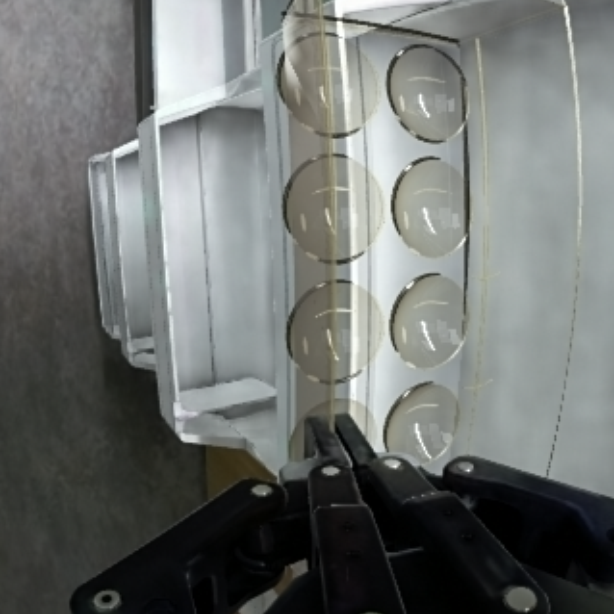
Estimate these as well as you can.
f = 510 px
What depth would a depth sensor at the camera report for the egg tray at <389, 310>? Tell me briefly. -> It's roughly 22 cm from the lens.
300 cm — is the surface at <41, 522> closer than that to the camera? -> Yes.
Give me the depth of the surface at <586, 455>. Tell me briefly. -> About 32 cm.
